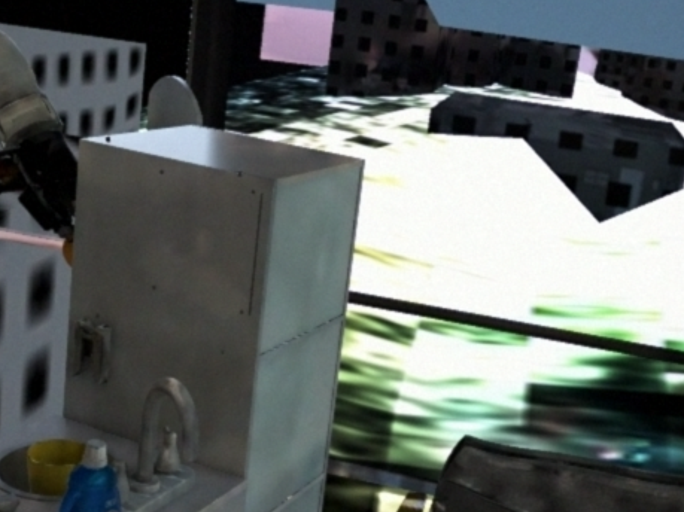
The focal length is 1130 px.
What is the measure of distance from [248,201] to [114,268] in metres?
0.222

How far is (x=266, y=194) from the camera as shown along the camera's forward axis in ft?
4.301

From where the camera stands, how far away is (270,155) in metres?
1.469

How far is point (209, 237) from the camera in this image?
1.357 meters

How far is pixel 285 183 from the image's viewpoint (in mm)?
1336

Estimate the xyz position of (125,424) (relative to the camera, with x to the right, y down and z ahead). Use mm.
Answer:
(-280, 219, 1465)

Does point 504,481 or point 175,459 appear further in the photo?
point 504,481

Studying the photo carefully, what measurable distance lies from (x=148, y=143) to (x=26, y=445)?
40.9 centimetres

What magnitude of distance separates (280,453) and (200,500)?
18.9cm

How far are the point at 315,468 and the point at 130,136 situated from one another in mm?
534

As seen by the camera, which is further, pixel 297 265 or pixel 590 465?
pixel 590 465

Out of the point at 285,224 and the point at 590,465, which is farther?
the point at 590,465

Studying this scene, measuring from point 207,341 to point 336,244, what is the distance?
233 millimetres

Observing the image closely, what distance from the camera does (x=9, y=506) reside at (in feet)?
4.009

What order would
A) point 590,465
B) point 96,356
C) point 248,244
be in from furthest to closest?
point 590,465
point 96,356
point 248,244

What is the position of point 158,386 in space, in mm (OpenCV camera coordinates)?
(-203, 144, 1251)

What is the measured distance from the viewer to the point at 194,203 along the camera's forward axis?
1.358 metres

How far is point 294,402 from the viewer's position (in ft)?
4.911

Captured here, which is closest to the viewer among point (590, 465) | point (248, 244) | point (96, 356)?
point (248, 244)

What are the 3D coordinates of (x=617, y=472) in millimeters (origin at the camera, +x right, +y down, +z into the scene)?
(515, 405, 2096)

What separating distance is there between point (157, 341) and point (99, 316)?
0.092 m

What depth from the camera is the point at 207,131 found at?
1.597 metres

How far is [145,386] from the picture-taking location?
1.440 metres
